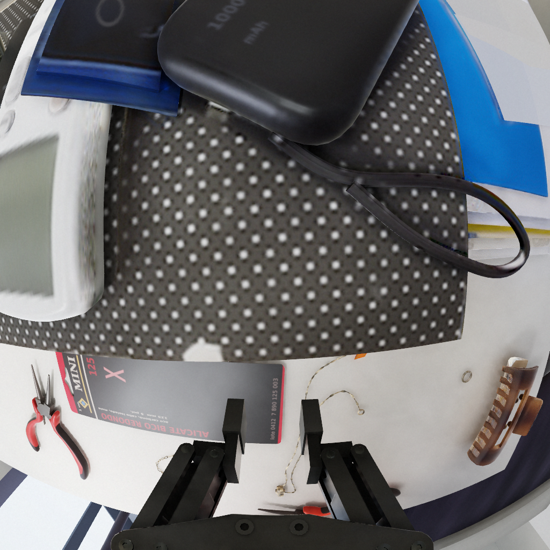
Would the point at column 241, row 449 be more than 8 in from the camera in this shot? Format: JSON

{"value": false}

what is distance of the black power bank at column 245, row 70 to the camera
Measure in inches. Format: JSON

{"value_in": 1.9}

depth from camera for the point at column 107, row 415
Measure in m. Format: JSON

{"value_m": 0.187}

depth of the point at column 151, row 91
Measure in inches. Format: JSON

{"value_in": 2.4}

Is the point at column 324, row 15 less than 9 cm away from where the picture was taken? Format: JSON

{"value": true}

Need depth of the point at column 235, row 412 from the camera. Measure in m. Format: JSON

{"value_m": 0.099}

